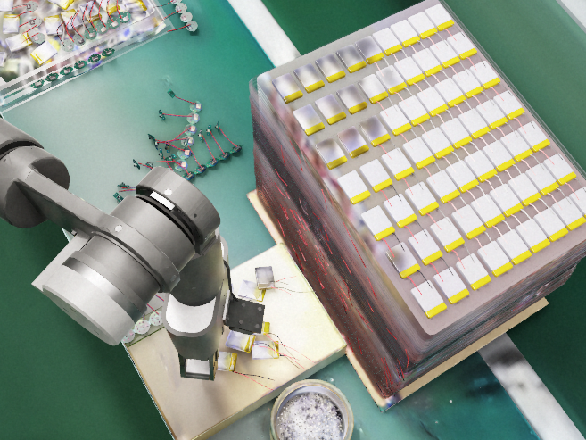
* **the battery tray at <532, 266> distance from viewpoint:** 0.656 m
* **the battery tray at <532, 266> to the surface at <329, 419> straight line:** 0.295 m
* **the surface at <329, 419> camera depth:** 0.818 m
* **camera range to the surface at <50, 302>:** 1.672 m
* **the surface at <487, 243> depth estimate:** 0.664 m
